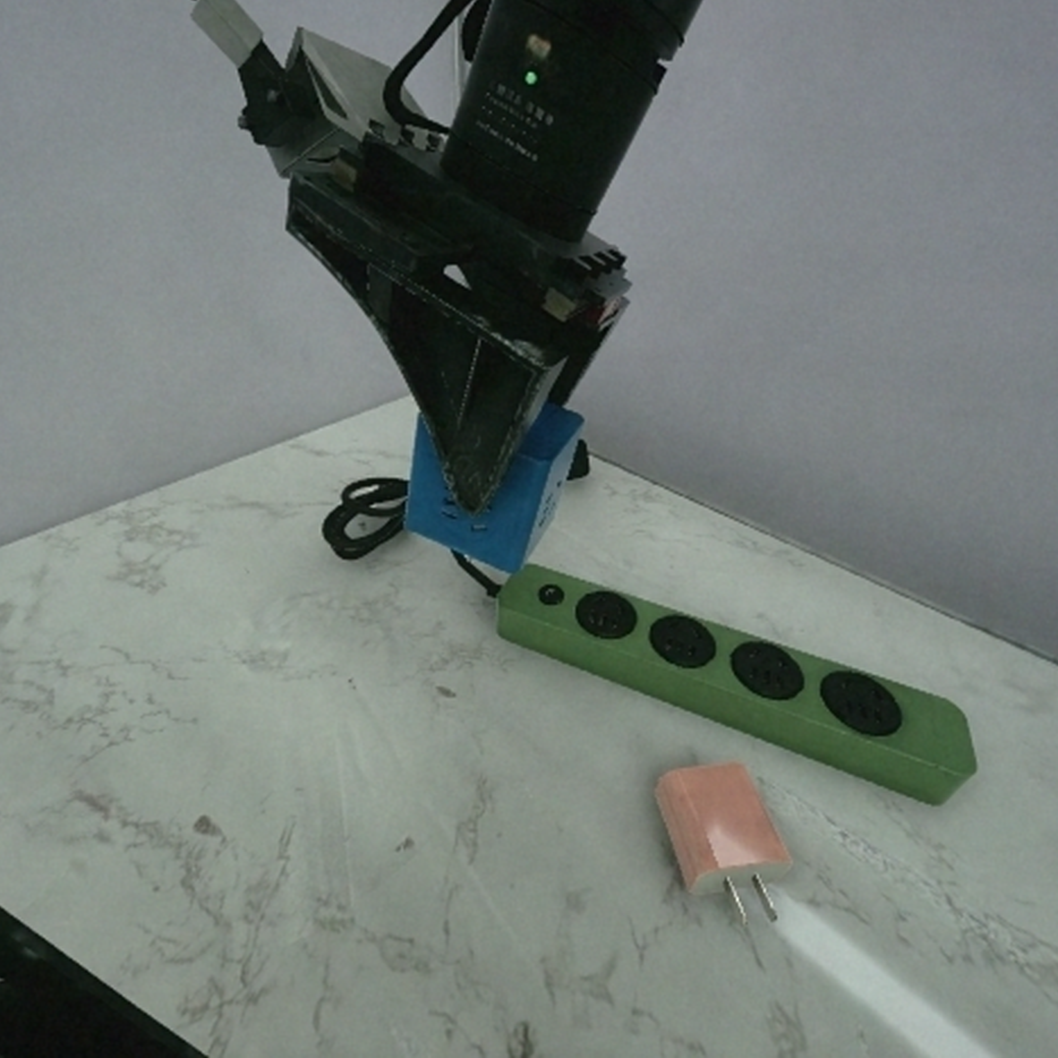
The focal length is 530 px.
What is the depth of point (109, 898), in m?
0.228
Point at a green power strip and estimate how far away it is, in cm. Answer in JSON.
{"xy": [932, 728], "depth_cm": 26.2}
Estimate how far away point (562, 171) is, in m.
0.163
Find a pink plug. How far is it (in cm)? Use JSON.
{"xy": [721, 816], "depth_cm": 23.0}
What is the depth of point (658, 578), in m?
0.387
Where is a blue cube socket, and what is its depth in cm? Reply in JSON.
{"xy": [427, 506], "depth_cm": 23.4}
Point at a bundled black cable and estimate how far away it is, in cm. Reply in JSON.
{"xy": [336, 522], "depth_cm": 39.6}
